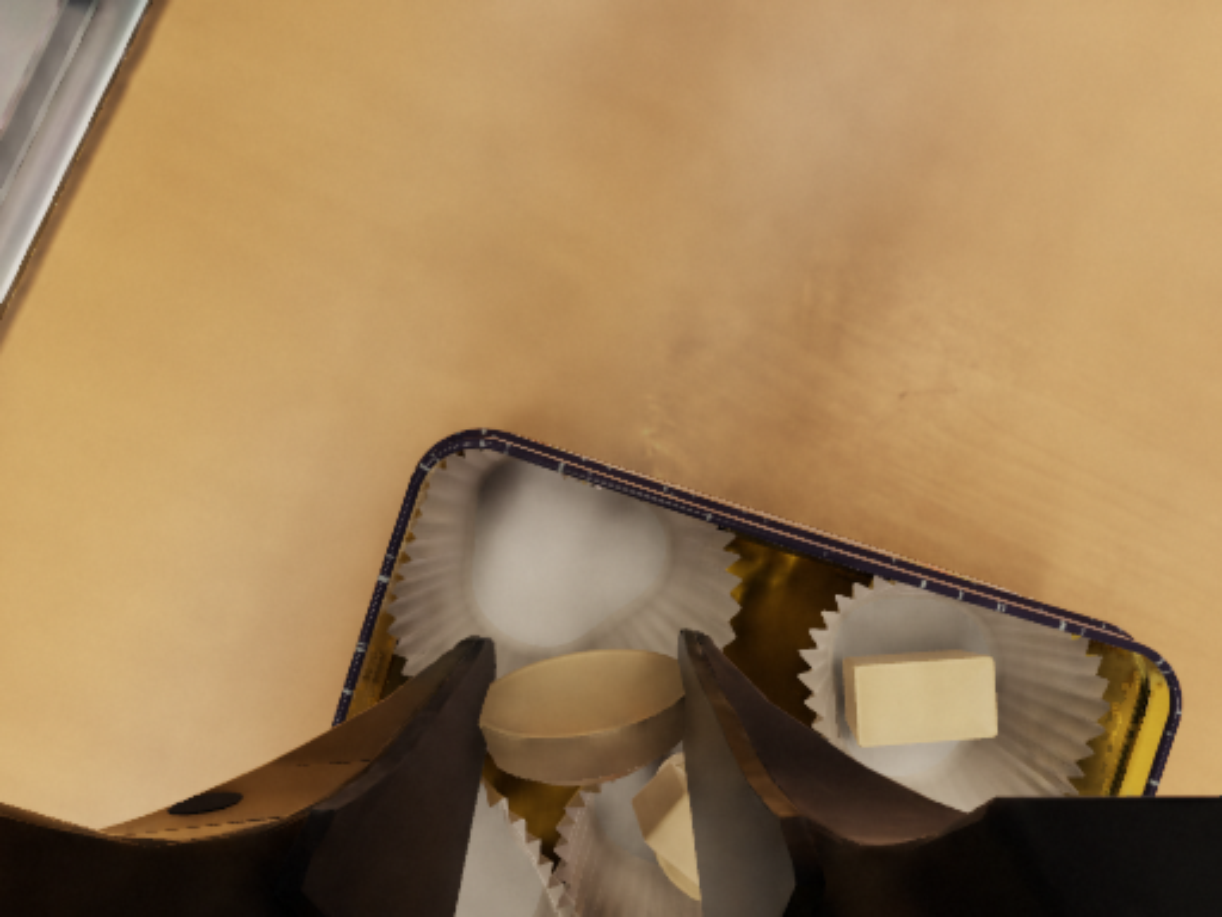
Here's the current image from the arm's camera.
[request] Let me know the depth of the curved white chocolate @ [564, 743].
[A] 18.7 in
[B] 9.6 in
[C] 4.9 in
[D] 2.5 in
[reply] [C] 4.9 in
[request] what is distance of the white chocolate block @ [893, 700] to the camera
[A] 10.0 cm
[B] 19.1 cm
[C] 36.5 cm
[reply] [B] 19.1 cm
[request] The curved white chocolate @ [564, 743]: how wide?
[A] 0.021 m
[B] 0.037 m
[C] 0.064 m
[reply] [B] 0.037 m
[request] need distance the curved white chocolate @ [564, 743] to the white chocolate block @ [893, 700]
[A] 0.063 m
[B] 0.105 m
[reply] [B] 0.105 m
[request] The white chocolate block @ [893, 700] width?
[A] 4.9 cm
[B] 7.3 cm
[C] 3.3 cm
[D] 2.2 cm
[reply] [D] 2.2 cm
